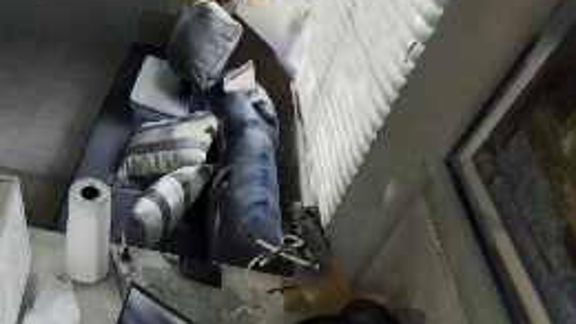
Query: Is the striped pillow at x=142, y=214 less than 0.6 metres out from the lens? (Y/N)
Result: N
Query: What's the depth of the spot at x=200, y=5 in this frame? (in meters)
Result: 2.184
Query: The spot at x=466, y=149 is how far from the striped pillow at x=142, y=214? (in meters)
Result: 0.891
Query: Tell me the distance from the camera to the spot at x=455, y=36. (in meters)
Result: 1.112
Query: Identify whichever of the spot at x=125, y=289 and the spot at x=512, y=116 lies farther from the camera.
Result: spot at x=125, y=289
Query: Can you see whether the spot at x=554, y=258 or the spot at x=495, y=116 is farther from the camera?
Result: spot at x=495, y=116
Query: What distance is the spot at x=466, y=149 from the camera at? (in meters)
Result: 0.917
